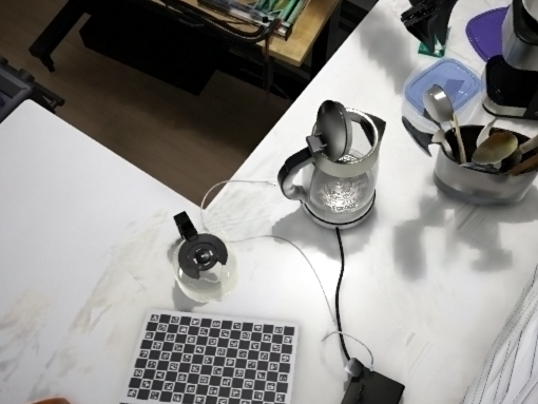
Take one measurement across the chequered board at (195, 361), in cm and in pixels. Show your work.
Physical span ≈ 29.7 cm
Edges: (133, 355), (294, 372)
Apparent span = sqrt((294 - 133)^2 + (372 - 355)^2) = 162 px
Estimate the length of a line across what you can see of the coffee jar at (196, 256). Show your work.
Physical span ≈ 12.1 cm
Edges: (173, 256), (237, 256)
Apparent span = 237 - 173 = 64 px
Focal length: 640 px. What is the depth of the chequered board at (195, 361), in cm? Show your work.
Distance from the camera = focal length * physical span / apparent span = 640 * 29.7 / 162 = 117.3 cm
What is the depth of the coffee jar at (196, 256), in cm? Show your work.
Distance from the camera = focal length * physical span / apparent span = 640 * 12.1 / 64 = 121.0 cm
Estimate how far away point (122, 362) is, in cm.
122.0
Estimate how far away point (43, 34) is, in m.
2.503
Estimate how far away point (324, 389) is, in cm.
120.1
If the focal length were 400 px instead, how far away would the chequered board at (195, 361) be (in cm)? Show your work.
Distance from the camera = focal length * physical span / apparent span = 400 * 29.7 / 162 = 73.3 cm
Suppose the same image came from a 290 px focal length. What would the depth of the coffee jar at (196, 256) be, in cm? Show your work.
Distance from the camera = focal length * physical span / apparent span = 290 * 12.1 / 64 = 54.8 cm
